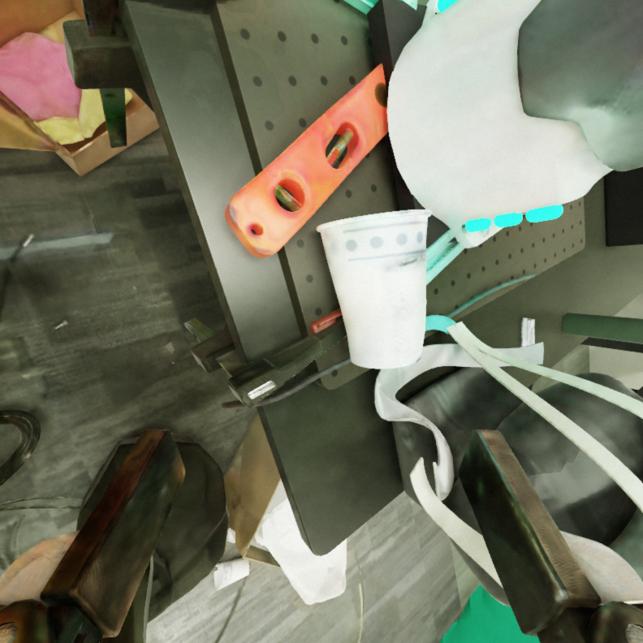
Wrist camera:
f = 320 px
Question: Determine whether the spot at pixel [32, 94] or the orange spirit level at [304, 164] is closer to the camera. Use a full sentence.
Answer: Of the spot at pixel [32, 94] and the orange spirit level at [304, 164], the one in front from the camera's view is the orange spirit level at [304, 164].

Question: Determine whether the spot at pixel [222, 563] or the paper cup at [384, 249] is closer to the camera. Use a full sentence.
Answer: Of the spot at pixel [222, 563] and the paper cup at [384, 249], the one in front from the camera's view is the paper cup at [384, 249].

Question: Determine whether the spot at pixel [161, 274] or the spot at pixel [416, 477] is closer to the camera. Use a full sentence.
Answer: Of the spot at pixel [161, 274] and the spot at pixel [416, 477], the one in front from the camera's view is the spot at pixel [416, 477].

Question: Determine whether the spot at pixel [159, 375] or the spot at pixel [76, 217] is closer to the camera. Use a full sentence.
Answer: Of the spot at pixel [159, 375] and the spot at pixel [76, 217], the one in front from the camera's view is the spot at pixel [76, 217].

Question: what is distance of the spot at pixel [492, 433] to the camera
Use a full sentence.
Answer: The distance between the lens and the spot at pixel [492, 433] is 8.7 centimeters.

